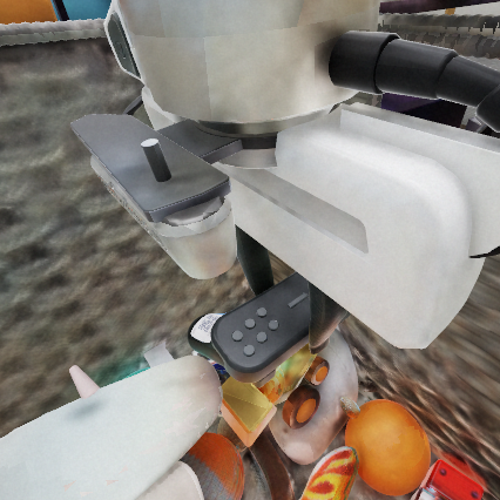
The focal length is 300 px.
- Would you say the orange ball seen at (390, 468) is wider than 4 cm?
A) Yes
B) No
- A
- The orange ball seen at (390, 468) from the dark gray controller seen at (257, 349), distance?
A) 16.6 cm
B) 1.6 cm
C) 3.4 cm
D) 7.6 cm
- A
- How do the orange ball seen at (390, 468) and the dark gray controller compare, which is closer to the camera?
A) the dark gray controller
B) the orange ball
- A
